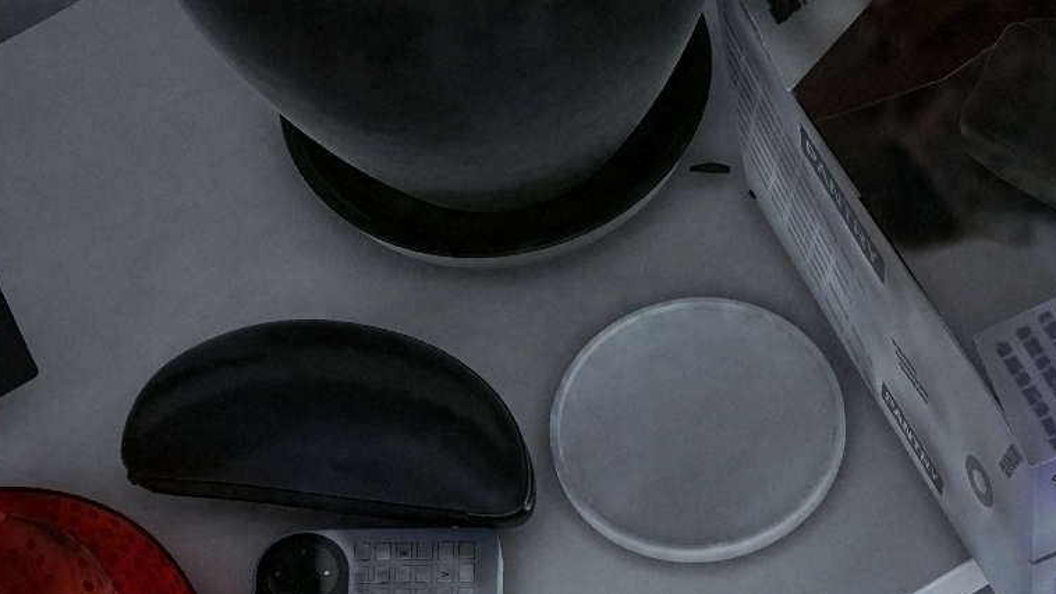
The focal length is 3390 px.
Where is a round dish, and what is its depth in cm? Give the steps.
Position in the image: (684, 459)
Endpoints: (550, 429), (845, 429)
Span in the image = 845 - 550 = 295 px
Physical span ≈ 11.5 cm
Distance = focal length · physical span / span in the image = 3390 · 11.5 / 295 = 132.2 cm
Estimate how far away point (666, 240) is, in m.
1.373
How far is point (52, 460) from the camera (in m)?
1.359
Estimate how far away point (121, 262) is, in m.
1.405
